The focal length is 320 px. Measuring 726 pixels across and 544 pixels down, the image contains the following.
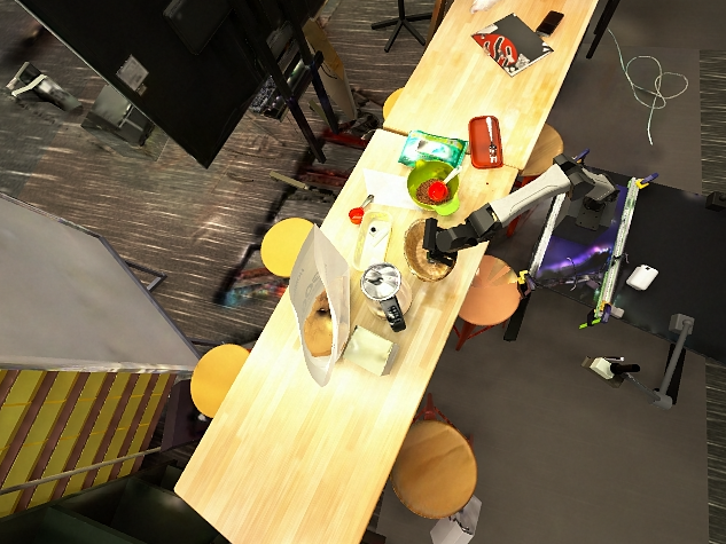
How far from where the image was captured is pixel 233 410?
3.625 ft

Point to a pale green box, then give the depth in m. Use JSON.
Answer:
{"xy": [365, 353], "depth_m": 0.924}

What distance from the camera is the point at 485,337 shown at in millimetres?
1901

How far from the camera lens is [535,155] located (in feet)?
4.899

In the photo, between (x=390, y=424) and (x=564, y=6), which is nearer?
(x=390, y=424)

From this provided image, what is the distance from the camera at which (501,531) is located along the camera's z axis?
5.265 feet

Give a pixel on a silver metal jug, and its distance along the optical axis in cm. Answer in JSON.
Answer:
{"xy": [380, 291], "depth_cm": 89.5}

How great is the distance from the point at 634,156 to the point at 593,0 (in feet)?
3.829

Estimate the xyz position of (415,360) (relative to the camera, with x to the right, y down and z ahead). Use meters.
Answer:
(0.173, 0.285, 1.030)

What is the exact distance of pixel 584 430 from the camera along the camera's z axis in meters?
1.656

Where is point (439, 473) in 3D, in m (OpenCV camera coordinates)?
(0.288, 0.751, 1.179)

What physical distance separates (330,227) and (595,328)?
1655mm

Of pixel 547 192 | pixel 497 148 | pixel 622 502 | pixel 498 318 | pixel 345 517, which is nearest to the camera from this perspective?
pixel 547 192

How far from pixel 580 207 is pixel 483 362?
1101 mm

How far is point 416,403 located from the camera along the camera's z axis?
990 millimetres

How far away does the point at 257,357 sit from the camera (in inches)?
45.06

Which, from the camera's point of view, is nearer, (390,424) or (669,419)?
(390,424)

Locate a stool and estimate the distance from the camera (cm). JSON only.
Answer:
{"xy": [439, 486], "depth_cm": 116.7}

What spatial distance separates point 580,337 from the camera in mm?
1792

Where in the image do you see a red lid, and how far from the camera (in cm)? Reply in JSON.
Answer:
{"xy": [482, 136], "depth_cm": 123.2}

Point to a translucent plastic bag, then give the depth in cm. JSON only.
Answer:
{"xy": [318, 325], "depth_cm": 104.3}

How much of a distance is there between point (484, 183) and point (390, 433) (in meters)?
0.921
